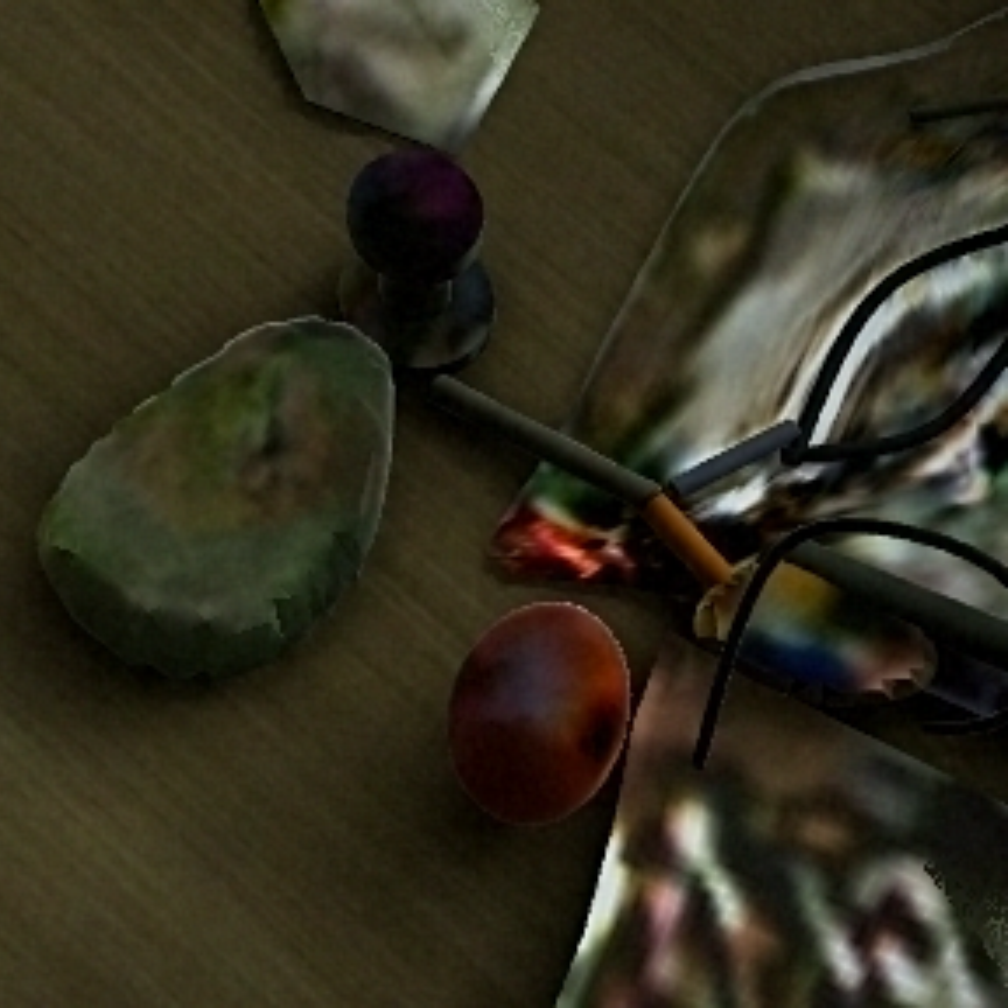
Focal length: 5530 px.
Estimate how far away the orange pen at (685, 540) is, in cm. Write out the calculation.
Real size ≈ 3.1 cm
Edge pixels: (651, 503), (724, 583)
Size in pixels = √((724 − 651)² + (583 − 503)²) = 108 px
Depth = focal length × real size / size in pixels = 5530 × 3.1 / 108 = 158.7 cm
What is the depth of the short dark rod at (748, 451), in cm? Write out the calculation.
Real size ≈ 4.0 cm
Edge pixels: (672, 489), (797, 427)
Size in pixels = √((797 − 672)² + (489 − 427)²) = 140 px
Depth = focal length × real size / size in pixels = 5530 × 4.0 / 140 = 158.0 cm
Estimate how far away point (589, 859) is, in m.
1.50
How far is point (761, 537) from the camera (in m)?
1.53
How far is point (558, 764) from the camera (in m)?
1.45
